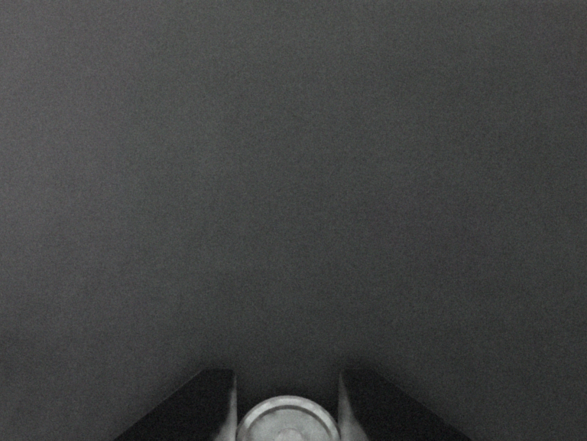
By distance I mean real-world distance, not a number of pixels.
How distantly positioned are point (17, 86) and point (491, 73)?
0.255 feet

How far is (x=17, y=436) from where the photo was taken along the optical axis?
10.8 cm

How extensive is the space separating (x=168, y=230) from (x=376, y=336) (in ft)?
0.114

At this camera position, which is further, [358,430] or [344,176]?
[344,176]

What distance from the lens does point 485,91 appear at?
13.1 centimetres

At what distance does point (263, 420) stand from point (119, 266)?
3.5cm

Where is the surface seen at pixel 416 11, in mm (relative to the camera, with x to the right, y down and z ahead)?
(21, -36, 137)

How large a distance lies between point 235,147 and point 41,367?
0.144 feet

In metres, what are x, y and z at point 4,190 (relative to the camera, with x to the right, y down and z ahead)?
(-0.045, -0.005, 0.122)

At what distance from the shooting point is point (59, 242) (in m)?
0.119

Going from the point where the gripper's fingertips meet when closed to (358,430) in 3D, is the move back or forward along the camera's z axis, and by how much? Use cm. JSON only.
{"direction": "back", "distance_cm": 2.0}

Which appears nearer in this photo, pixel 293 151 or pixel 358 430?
pixel 358 430

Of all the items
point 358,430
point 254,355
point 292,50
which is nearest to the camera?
point 358,430

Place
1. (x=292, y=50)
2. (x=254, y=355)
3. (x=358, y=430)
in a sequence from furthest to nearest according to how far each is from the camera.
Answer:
(x=292, y=50) > (x=254, y=355) > (x=358, y=430)

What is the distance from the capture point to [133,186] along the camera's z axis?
0.123m

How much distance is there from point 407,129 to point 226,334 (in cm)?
4.4

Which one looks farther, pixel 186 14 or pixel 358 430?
pixel 186 14

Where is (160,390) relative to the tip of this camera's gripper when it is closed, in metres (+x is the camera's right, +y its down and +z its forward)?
(-0.016, 0.000, 0.012)

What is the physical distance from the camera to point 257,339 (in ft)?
0.373

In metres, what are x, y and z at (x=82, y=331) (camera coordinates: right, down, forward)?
(-0.030, 0.016, 0.114)

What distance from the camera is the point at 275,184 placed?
0.405ft

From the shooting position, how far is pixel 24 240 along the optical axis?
119mm

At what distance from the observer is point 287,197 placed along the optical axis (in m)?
0.123

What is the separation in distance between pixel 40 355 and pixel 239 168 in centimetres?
4.1

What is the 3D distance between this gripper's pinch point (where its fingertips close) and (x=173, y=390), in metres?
0.019

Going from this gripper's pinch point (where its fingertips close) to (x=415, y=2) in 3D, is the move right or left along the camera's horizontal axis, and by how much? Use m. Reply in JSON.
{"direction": "right", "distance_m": 0.023}

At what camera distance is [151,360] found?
0.368ft
